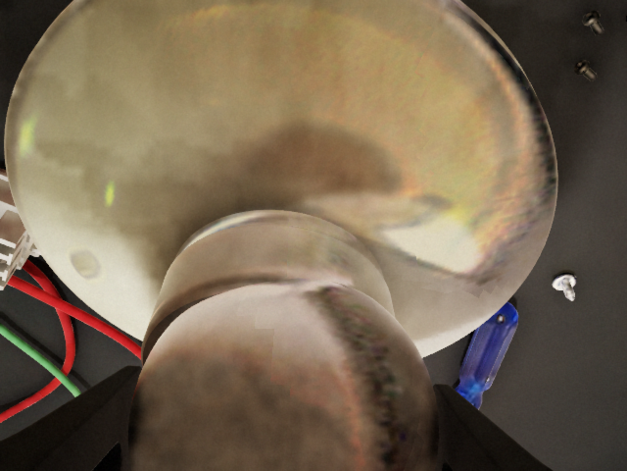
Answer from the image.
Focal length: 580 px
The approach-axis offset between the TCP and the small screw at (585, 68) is 10 centimetres.
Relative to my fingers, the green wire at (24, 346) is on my left.
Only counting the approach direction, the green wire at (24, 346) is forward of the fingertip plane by 14 centimetres.
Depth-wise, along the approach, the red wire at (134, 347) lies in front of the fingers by 13 centimetres.
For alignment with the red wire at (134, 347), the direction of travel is left.
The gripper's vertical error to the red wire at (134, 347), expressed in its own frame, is 9 centimetres down.
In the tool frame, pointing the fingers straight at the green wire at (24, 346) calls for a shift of 14 centimetres to the left and 9 centimetres down.
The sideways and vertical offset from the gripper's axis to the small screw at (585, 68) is 9 centimetres to the right and 5 centimetres up.
